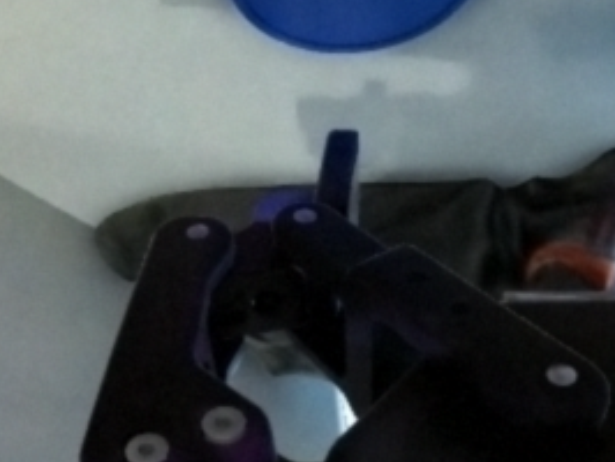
(1) ok so the point at (320, 42) and the point at (456, 294), which one is further away from the camera in this shot
Solution: point at (320, 42)
(2) ok so the point at (537, 190) and the point at (398, 303), which one is further away from the camera in this shot
Solution: point at (537, 190)
(3) ok so the point at (179, 456) and the point at (227, 340), which one is further away from the camera in this shot
Solution: point at (227, 340)
(4) The point at (204, 389) — depth? Report lengths in millimeters. Digits only.
Solution: 83
(5) How far apart are the point at (227, 340) and the point at (398, 303) in real space, point to point? Report lengths in millimeters. Digits only.
Solution: 45
(6) Could you work out the distance between the point at (204, 389) and the point at (179, 456)? Report lengths in millimeters. Digits only.
Solution: 11
(7) Determine the distance from the point at (456, 294) to the point at (320, 42). Report lengths in millimeters. Digits only.
Solution: 141
